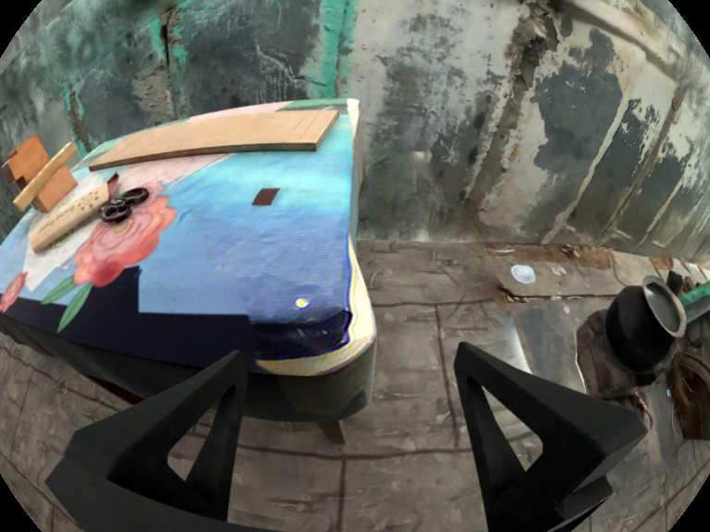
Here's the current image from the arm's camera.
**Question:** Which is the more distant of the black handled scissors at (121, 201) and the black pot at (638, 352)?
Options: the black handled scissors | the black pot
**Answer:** the black pot

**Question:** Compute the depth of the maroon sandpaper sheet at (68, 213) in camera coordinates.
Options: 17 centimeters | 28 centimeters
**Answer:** 28 centimeters

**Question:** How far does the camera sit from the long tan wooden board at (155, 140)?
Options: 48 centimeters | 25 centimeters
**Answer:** 48 centimeters

